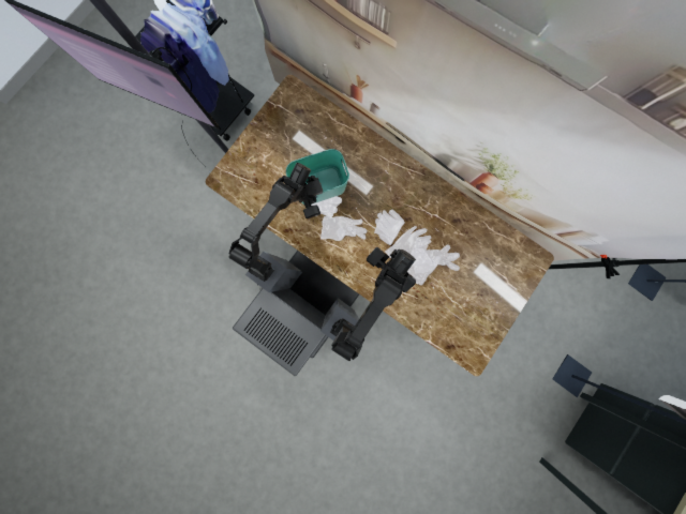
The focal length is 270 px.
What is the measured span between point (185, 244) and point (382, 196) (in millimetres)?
1545

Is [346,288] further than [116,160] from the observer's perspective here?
No

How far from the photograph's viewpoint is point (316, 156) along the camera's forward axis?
1.143m

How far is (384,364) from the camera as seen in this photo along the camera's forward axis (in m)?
1.969

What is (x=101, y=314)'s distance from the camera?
6.402 feet

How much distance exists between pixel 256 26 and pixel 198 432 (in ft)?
10.265

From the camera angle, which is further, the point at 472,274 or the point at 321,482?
the point at 321,482

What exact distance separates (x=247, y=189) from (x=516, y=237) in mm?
1330

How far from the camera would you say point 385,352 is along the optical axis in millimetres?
1976

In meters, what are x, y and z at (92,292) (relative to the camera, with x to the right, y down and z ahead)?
(-1.829, 0.262, 1.962)

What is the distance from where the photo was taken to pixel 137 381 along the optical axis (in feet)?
6.297

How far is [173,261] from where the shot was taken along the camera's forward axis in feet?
6.542

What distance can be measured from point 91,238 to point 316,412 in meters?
2.100

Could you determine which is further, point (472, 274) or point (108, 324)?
point (108, 324)

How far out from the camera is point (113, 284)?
1971 millimetres

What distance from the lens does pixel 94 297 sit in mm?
1960

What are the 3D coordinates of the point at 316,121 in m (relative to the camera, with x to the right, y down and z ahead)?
(-0.131, -0.674, 1.336)
